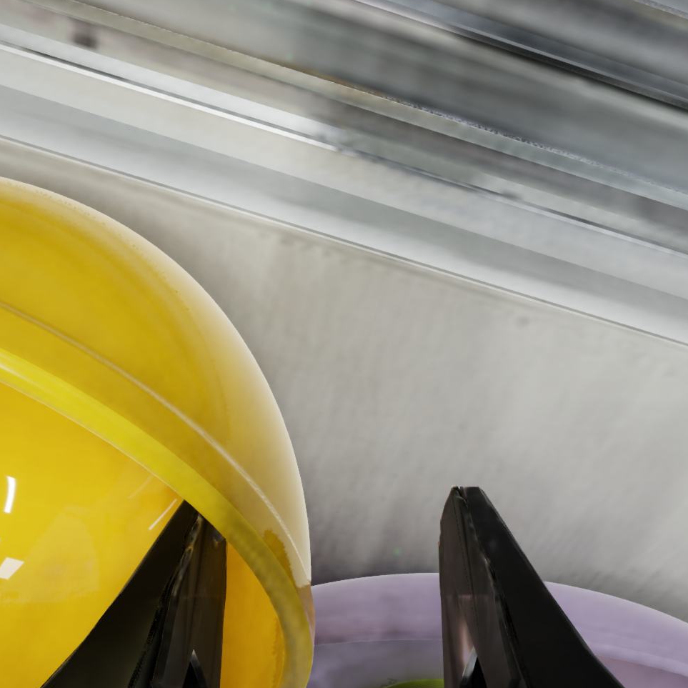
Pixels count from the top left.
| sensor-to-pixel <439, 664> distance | 19.4 cm. |
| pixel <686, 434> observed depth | 13.4 cm. |
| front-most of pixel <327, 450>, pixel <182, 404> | Pixel <182, 404>. |
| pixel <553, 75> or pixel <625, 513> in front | Pixel <553, 75>. |
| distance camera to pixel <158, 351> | 7.0 cm. |
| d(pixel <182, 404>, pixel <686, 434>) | 10.7 cm. |
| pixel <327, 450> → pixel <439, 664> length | 8.9 cm. |
